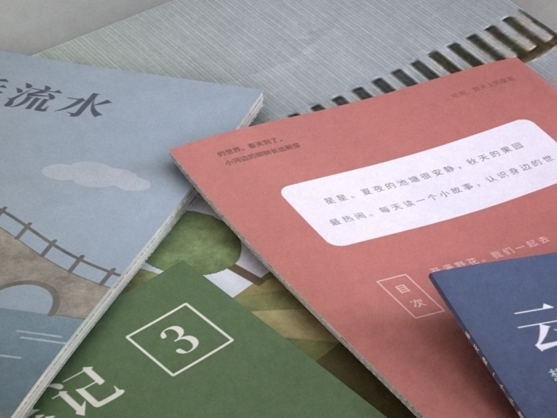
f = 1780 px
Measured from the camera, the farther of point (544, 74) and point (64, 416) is point (544, 74).
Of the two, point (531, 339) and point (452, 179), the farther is point (452, 179).
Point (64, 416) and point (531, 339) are 15 cm apart.
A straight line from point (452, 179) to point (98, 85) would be 16 cm long.
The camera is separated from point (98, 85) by 74 cm.
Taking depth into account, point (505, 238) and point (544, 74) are 12 cm apart.
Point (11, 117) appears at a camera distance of 72 cm.
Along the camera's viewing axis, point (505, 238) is 66 cm out.
